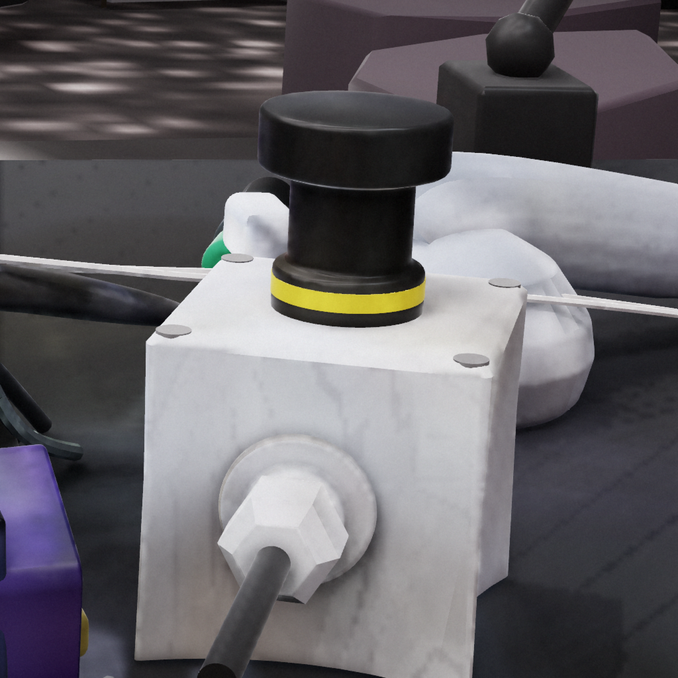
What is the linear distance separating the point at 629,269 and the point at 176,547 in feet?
0.86

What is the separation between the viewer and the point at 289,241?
51.0 centimetres

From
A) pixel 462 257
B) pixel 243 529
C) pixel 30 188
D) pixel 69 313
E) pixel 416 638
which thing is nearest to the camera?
pixel 243 529

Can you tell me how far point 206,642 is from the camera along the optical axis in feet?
1.67

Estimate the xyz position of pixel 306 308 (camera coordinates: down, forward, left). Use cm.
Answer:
(-0.6, 50.2, 0.7)

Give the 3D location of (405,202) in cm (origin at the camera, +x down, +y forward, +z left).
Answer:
(-2.8, 50.2, -1.4)

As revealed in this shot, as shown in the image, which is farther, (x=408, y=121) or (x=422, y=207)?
(x=422, y=207)

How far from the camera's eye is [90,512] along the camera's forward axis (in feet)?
1.94

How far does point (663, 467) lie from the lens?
645 millimetres

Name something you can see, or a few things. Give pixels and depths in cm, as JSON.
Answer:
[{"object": "stop button", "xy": [334, 489], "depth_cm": 48.9}]

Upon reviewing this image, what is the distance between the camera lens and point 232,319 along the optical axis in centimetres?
50.2

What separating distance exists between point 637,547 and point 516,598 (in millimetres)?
48

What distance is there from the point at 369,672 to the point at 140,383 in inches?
7.98

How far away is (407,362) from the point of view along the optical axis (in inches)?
18.97

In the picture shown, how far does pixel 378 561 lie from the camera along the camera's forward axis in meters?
0.50

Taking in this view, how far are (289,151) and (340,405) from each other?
52mm

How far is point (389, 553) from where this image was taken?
0.50 m

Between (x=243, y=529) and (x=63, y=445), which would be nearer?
(x=243, y=529)
